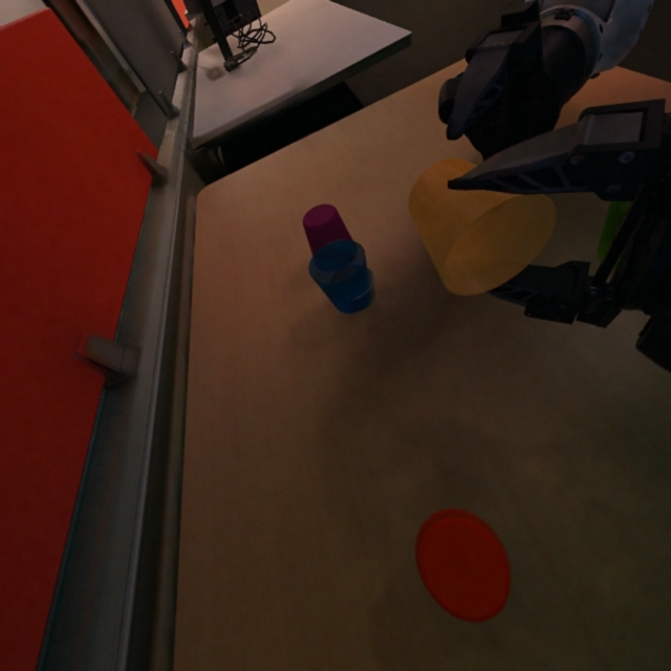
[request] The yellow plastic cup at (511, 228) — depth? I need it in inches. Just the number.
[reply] 9.1
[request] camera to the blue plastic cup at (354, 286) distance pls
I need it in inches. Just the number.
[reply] 15.6
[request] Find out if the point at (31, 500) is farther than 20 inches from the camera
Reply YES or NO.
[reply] NO
